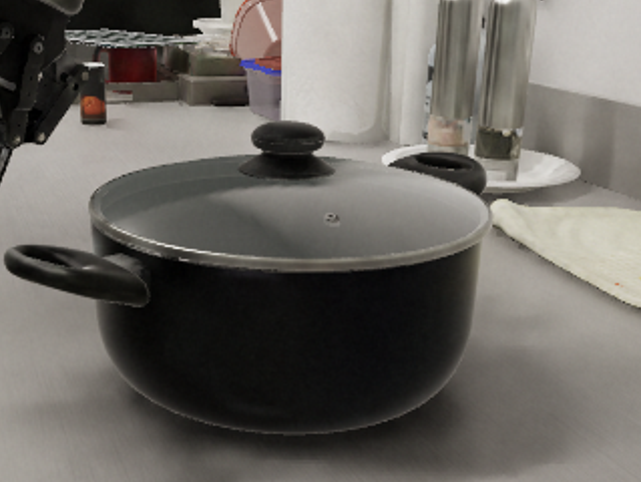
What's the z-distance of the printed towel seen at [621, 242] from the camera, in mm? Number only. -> 902
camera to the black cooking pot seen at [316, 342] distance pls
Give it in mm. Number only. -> 484
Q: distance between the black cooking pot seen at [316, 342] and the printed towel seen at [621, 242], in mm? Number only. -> 505
